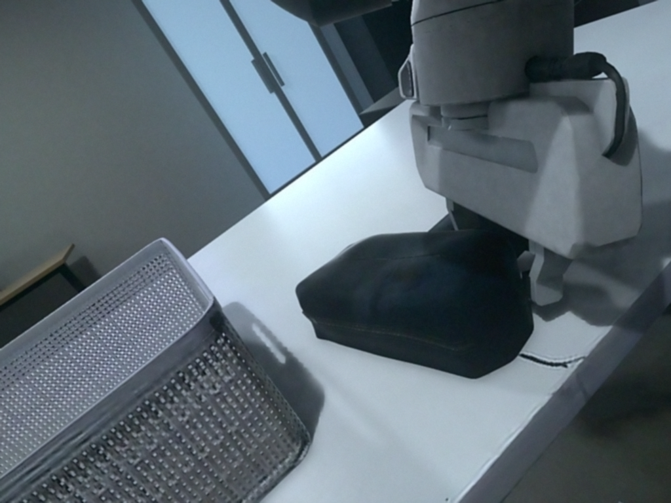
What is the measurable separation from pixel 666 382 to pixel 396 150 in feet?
2.654

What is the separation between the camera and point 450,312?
26.3 cm

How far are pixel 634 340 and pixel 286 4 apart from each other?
0.856 feet

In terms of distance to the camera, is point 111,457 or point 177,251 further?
point 177,251

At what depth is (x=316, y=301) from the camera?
373mm

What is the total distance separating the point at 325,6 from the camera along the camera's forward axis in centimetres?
16.8

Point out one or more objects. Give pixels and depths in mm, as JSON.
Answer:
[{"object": "grey container", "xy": [221, 427], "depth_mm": 261}, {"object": "black pencil case", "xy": [459, 288], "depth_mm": 267}]

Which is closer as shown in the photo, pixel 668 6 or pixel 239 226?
pixel 668 6

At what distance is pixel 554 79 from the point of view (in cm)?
22.1

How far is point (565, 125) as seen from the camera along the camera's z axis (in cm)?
19.8

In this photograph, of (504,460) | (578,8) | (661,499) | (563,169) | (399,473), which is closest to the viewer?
(563,169)

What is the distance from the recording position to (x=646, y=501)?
0.848 metres

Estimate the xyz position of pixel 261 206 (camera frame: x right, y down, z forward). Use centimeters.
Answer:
(-15.7, -9.6, 97.5)

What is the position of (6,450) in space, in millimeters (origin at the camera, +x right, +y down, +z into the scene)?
(-326, 197, 454)

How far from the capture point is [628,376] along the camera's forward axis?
106.8 cm

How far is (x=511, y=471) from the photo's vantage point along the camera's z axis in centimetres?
23.4

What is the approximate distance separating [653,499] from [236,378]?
95.1 centimetres

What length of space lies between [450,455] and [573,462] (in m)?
0.919
